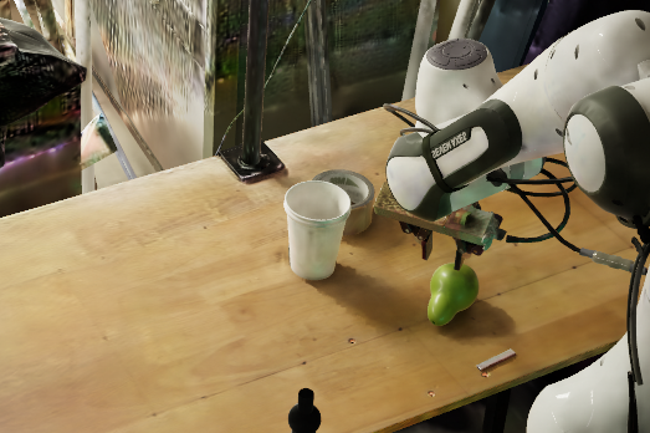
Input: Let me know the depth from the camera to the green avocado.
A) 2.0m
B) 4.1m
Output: A
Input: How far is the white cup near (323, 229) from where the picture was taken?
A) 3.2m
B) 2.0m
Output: B
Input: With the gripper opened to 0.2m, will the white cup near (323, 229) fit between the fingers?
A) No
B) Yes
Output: B
